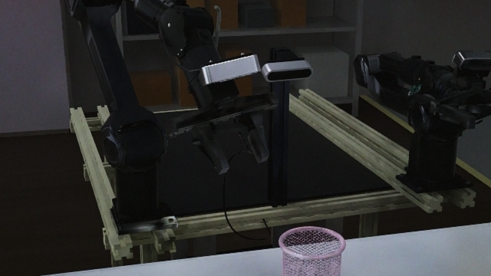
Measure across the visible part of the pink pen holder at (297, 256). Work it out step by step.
Physical size ≈ 7.8 cm
Edges: (282, 251), (343, 251)
Size in pixels = 343 − 282 = 61 px
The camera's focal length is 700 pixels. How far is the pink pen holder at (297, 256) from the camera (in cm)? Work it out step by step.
Distance = focal length × physical size ÷ size in pixels = 700 × 7.8 ÷ 61 = 89.5 cm
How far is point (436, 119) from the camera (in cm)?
130.2
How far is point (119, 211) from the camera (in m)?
1.214
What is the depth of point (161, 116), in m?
1.913
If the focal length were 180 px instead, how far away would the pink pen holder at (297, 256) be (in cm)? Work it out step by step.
Distance = focal length × physical size ÷ size in pixels = 180 × 7.8 ÷ 61 = 23.0 cm
